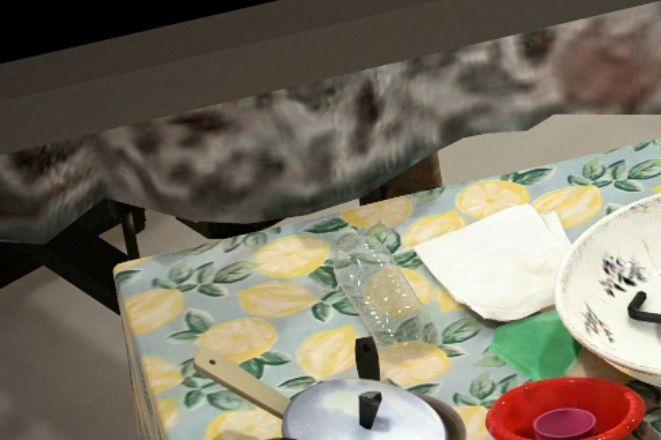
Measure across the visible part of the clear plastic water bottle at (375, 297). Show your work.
True span: about 6.0 cm
Opposite edges: (356, 310), (406, 278)
Span in the image = sqrt((406 - 356)^2 + (310 - 278)^2) = 59 px
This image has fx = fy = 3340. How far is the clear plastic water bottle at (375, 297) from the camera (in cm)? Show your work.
Distance = focal length * true span / span in the image = 3340 * 6.0 / 59 = 339.7 cm
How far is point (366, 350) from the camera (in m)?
3.27
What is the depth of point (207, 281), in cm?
347.6
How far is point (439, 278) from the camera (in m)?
3.42
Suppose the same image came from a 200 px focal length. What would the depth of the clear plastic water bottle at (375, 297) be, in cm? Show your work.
Distance = focal length * true span / span in the image = 200 * 6.0 / 59 = 20.3 cm
